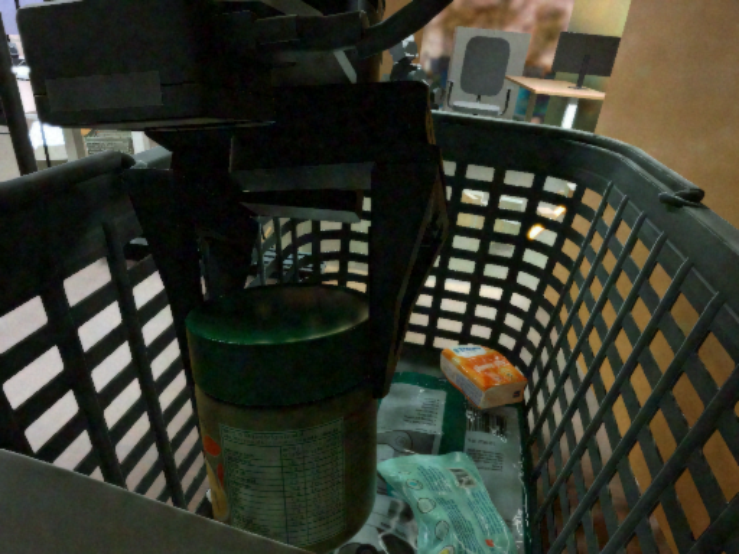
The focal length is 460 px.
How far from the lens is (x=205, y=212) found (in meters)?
0.176

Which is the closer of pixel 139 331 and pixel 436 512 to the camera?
pixel 139 331

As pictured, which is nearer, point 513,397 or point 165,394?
point 513,397

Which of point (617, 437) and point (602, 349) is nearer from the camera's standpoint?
point (617, 437)

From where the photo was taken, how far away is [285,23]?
0.093 meters

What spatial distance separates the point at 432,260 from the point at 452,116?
10.43 inches

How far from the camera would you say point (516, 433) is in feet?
1.314

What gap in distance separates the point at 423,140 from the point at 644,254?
398 millimetres

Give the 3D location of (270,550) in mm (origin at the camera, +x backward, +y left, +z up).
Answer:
(-60, 13, -36)

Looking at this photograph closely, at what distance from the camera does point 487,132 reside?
40.9cm

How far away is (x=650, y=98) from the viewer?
482 mm

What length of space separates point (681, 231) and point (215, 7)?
0.817ft

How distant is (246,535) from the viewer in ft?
0.204

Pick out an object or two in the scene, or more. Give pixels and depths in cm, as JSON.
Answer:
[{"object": "orange tissue pack", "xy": [505, 387], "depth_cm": 40.6}, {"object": "grey plastic basket", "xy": [699, 250], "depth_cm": 22.6}]

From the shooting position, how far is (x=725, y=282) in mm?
200

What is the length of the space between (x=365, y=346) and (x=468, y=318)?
33.9cm

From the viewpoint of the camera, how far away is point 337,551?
11.86 inches

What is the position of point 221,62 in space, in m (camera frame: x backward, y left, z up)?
(-0.099, 0.032, 0.046)
